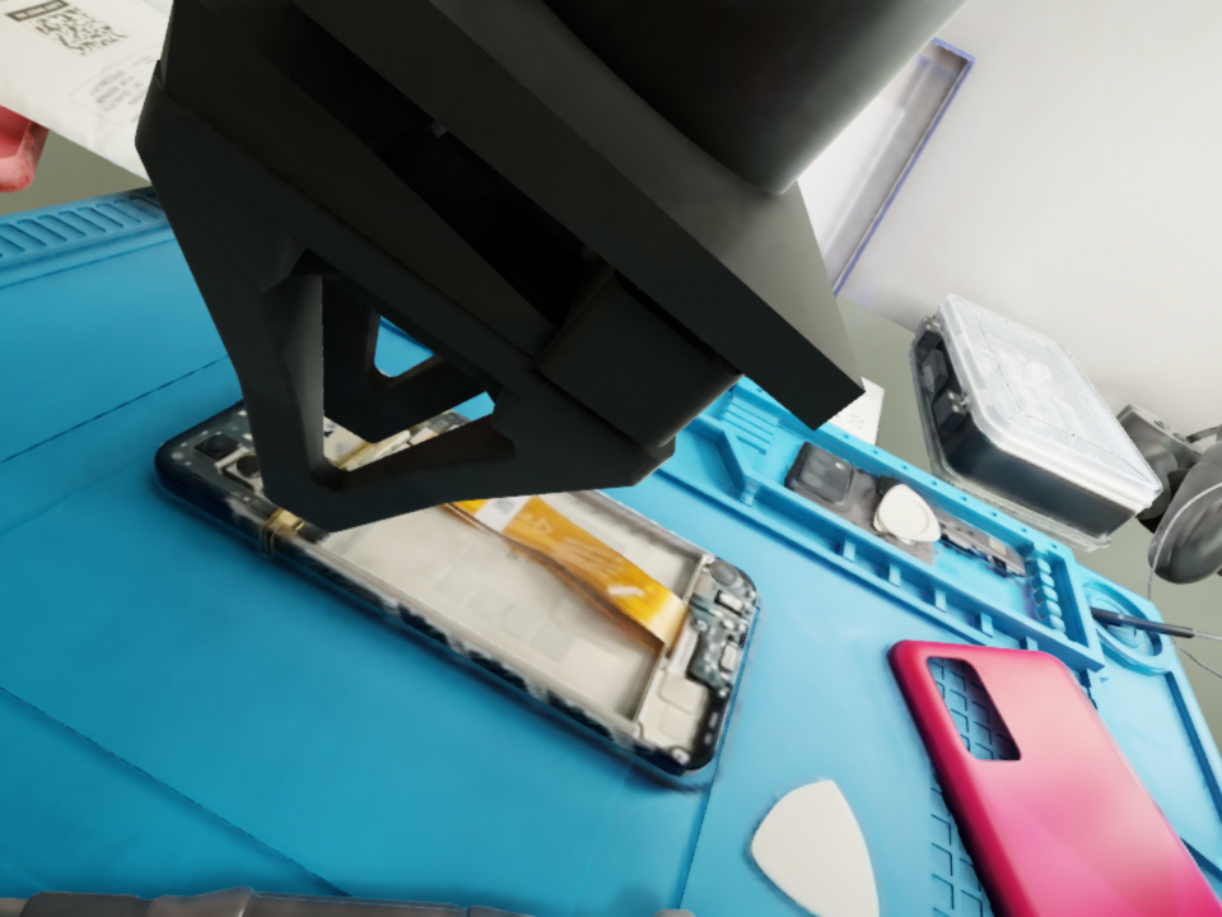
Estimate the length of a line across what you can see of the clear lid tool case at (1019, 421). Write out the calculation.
Actual span ≈ 14.6 cm
Edges: (910, 364), (1159, 495)
Apparent span = √((1159 - 910)² + (495 - 364)²) = 281 px
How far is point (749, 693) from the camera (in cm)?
18.7
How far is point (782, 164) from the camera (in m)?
0.075
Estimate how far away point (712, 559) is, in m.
0.211
